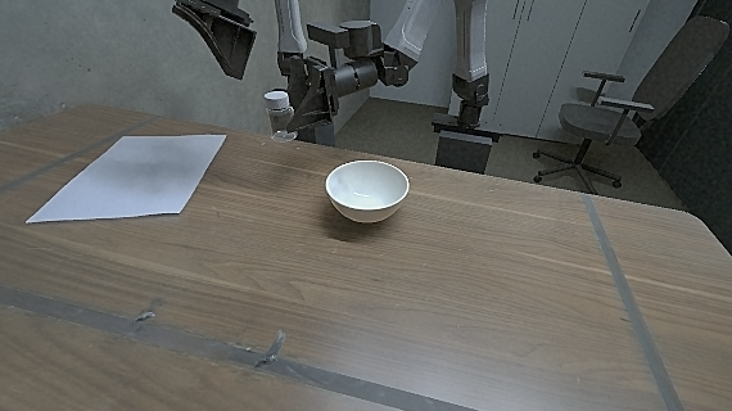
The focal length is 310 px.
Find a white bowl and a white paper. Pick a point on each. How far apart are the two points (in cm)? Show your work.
White bowl: pixel (378, 189), depth ≈ 58.5 cm
White paper: pixel (152, 170), depth ≈ 60.6 cm
Offset across the image ≈ 44.7 cm
Depth offset = 60.6 − 58.5 = 2.1 cm
Distance = √(offset across the image² + depth offset²) = √(44.7² + 2.1²) = 44.7 cm
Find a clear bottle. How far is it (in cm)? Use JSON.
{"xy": [284, 116], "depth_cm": 51.7}
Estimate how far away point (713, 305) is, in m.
0.451
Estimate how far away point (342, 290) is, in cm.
42.4
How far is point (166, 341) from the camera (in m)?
0.354
